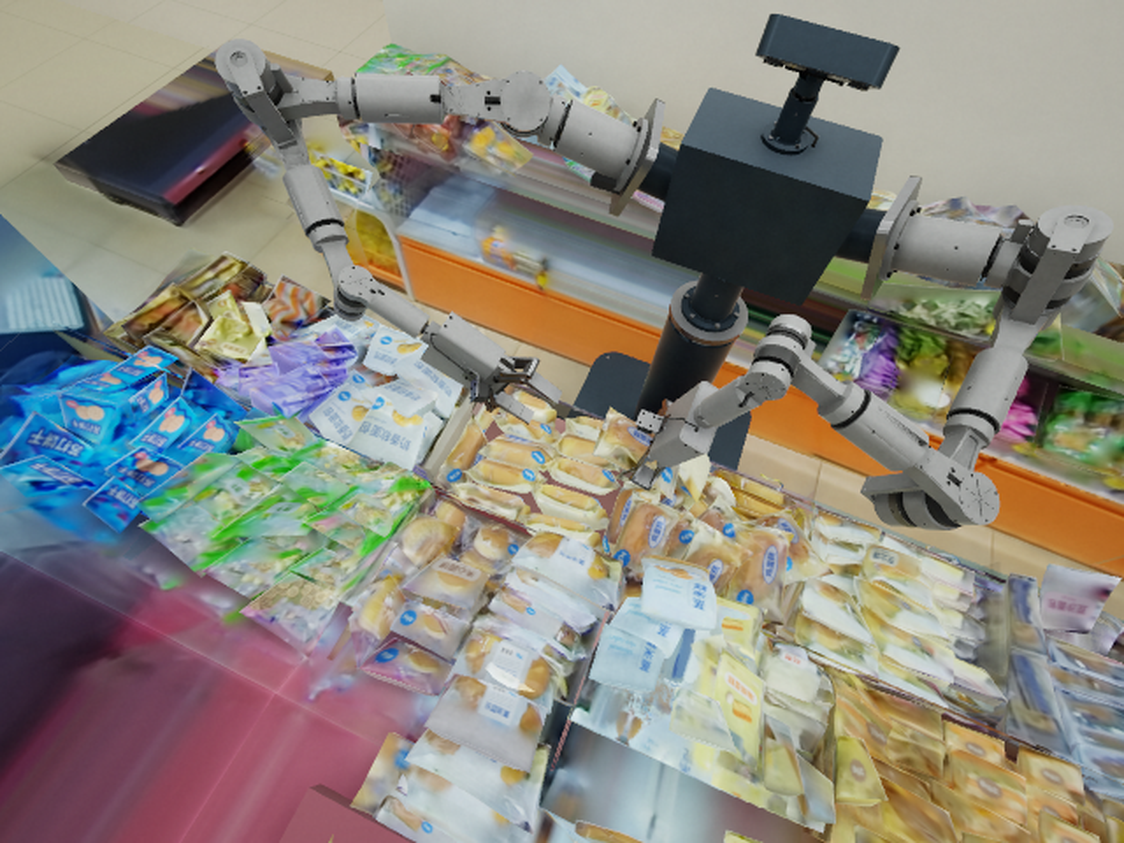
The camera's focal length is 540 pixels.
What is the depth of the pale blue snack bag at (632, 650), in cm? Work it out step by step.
Actual size ≈ 9.2 cm
Opposite edges: (615, 686), (649, 616)
Size in the image = √((649 − 615)² + (686 − 616)²) = 78 px
Distance from the camera = focal length × actual size ÷ size in the image = 540 × 9.2 ÷ 78 = 63.7 cm
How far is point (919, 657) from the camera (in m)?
0.83
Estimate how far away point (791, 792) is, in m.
0.61
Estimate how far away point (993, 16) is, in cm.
114.9
